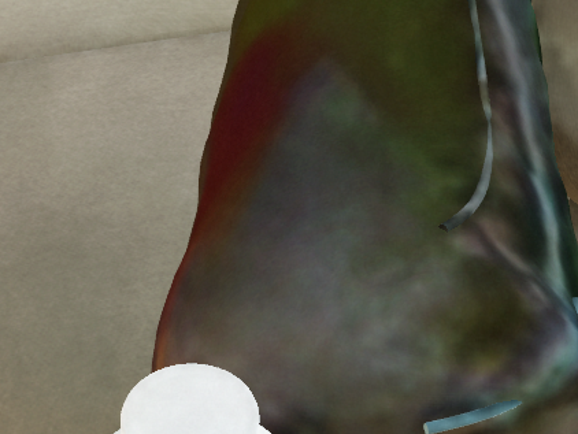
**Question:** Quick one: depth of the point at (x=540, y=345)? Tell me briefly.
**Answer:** Roughly 0.427 m.

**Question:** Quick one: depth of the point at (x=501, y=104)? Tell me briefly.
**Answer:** Roughly 0.531 m.

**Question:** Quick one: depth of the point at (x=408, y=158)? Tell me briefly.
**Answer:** Roughly 0.480 m.

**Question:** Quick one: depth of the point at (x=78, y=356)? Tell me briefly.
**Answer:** Roughly 0.768 m.

